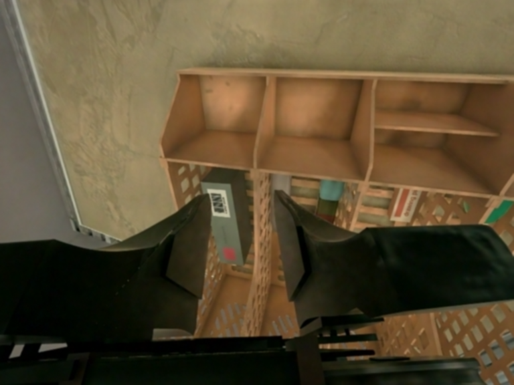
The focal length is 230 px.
TCP approach distance pixel (163, 140) (centimetres) ... 6.3
TCP approach distance pixel (307, 196) (centimetres) ... 6.6
TCP approach distance pixel (152, 75) (centimetres) ... 16.8
L/R of pixel (152, 75) w.r.t. gripper ... left
sideways alignment to pixel (163, 140) (centimetres; positive means right) ... -6.3
sideways move to pixel (307, 196) (centimetres; use signs: + is right) ... +7.8
